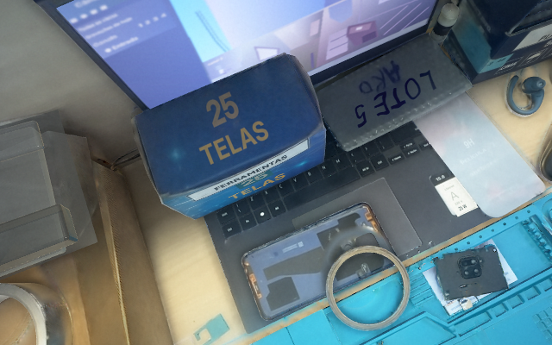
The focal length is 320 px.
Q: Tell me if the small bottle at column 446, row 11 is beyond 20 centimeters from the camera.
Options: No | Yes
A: Yes
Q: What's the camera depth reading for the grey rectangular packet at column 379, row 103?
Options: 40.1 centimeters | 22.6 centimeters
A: 40.1 centimeters
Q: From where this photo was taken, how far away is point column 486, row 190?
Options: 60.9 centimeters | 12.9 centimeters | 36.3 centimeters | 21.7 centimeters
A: 36.3 centimeters
